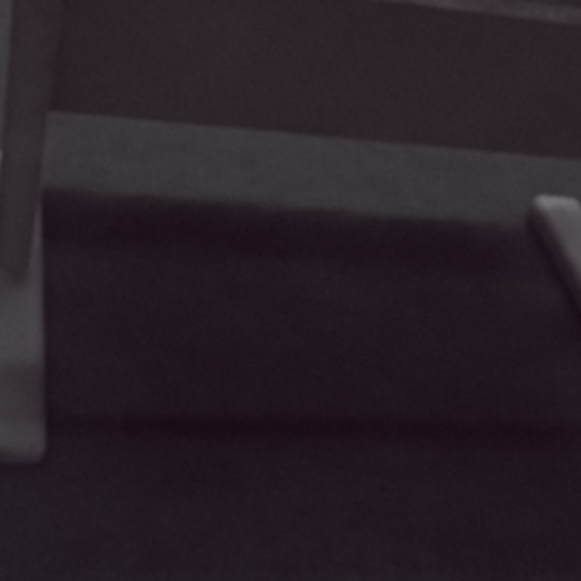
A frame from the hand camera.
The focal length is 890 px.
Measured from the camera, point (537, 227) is 1.17 metres away.
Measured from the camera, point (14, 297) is 0.82 metres away.
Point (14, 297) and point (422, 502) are 0.42 metres apart.
